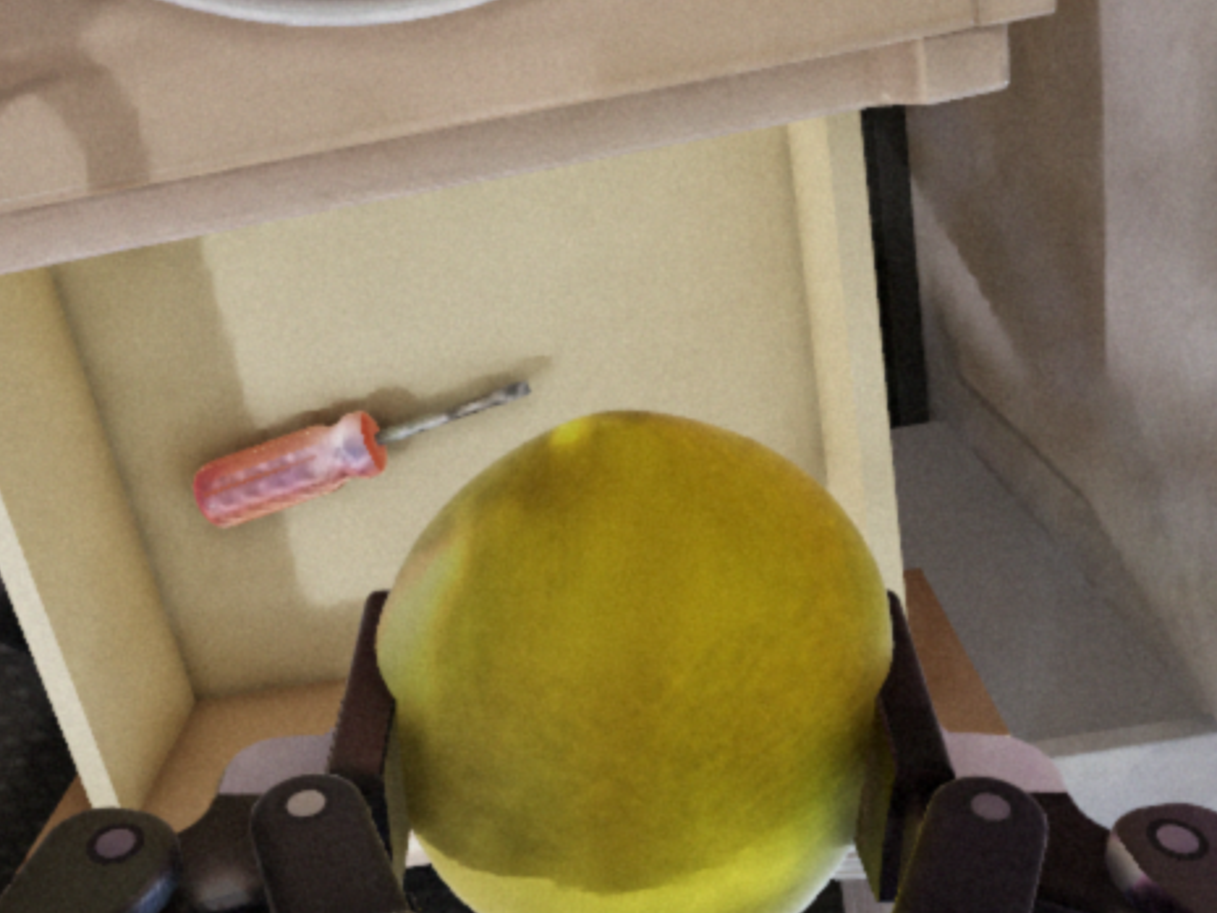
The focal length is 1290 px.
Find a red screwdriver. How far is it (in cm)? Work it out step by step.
Location: (365, 451)
Edges: (196, 502), (531, 387)
Size in pixels = sqrt((531 - 196)**2 + (502 - 387)**2) = 354 px
Real size ~ 14.8 cm
Depth = focal length * real size / size in pixels = 1290 * 14.8 / 354 = 53.9 cm
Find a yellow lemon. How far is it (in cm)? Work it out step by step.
Location: (556, 733)
Edges: (377, 640), (868, 743)
Size in pixels = sqrt((868 - 377)**2 + (743 - 640)**2) = 502 px
Real size ~ 5.9 cm
Depth = focal length * real size / size in pixels = 1290 * 5.9 / 502 = 15.2 cm
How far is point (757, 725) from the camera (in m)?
0.140
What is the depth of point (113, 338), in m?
0.541
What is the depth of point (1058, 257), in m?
0.647
